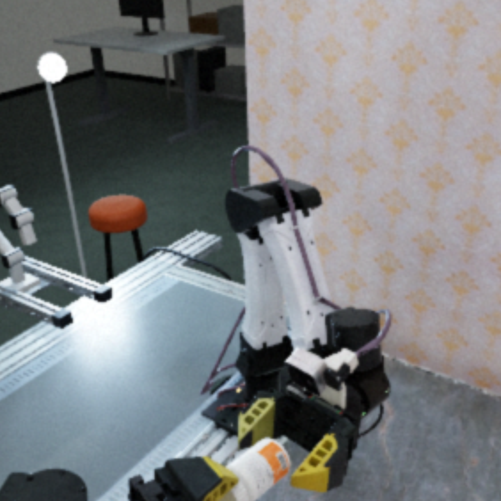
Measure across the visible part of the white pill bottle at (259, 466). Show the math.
Real span ≈ 4.3 cm
Edge pixels: (247, 449), (272, 484)
Span in the image = √((272 - 247)² + (484 - 449)²) = 43 px
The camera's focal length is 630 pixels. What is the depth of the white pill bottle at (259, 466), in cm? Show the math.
Depth = focal length · real span / span in the image = 630 · 4.3 / 43 = 63.0 cm
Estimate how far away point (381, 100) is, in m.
1.082
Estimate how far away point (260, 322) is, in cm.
97.6
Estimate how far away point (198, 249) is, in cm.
166.2
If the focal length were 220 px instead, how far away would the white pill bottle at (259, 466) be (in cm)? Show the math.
Depth = focal length · real span / span in the image = 220 · 4.3 / 43 = 22.0 cm
